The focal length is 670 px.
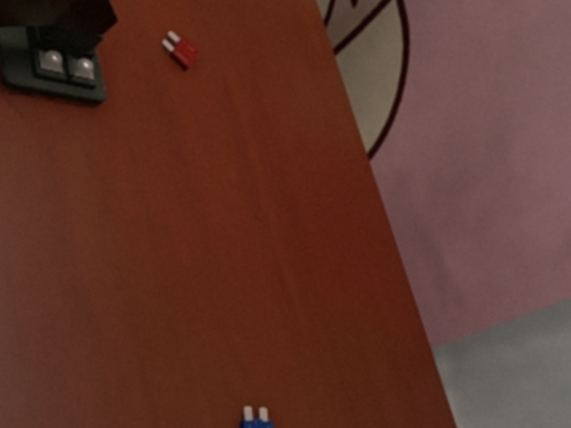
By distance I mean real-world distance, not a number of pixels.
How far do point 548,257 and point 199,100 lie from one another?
0.226 m

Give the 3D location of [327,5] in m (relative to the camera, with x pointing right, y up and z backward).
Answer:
(0.034, 0.164, -0.535)

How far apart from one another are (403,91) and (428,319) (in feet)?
0.534

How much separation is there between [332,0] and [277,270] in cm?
25.1

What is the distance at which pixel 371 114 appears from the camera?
0.501 meters

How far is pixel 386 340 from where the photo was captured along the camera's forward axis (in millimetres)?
425

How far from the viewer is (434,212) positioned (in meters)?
0.457

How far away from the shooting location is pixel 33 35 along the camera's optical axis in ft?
1.043

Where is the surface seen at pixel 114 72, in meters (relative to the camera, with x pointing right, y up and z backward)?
(-0.087, 0.073, -0.359)

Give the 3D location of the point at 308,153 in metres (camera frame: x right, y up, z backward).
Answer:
(0.016, 0.040, -0.449)

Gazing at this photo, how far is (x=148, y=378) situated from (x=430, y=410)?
20.7 cm

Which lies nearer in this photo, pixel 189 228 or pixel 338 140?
pixel 189 228

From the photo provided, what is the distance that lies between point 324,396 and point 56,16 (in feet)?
0.750

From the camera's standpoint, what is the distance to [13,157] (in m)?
0.299

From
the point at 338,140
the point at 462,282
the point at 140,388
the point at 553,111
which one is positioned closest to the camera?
the point at 140,388

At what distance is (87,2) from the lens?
11.52 inches

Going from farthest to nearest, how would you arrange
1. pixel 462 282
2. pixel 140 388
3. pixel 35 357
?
pixel 462 282 > pixel 140 388 > pixel 35 357

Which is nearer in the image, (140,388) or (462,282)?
(140,388)

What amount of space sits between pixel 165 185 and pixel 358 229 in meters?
0.152

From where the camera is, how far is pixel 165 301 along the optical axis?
1.055 feet

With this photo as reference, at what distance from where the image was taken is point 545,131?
39.3 centimetres

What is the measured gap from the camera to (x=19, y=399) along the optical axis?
259 millimetres

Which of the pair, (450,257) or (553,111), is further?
(450,257)
